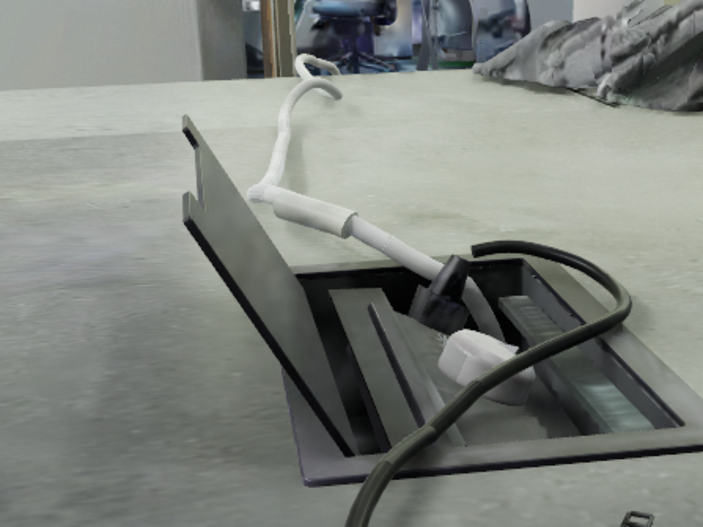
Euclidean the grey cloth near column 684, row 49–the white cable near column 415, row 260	0.528 metres
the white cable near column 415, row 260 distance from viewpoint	0.552 metres
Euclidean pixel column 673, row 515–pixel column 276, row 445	0.125 metres
